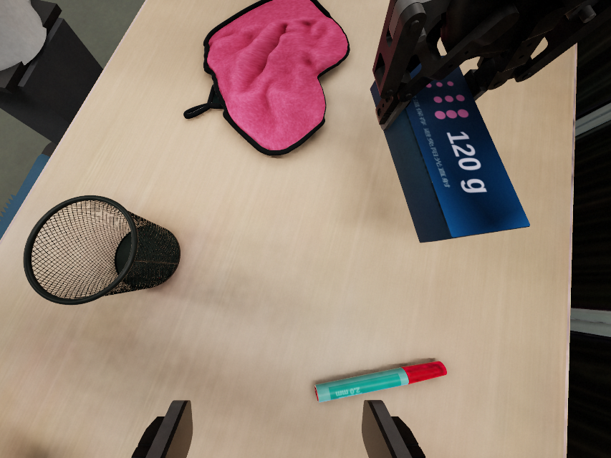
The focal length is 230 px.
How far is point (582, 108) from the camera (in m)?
0.57
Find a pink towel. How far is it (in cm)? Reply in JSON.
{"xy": [281, 92], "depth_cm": 32.0}
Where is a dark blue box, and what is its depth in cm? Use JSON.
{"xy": [434, 150], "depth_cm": 18.4}
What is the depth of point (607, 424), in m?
0.46
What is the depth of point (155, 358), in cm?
26.7
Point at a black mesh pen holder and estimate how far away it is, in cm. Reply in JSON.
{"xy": [132, 252], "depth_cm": 19.4}
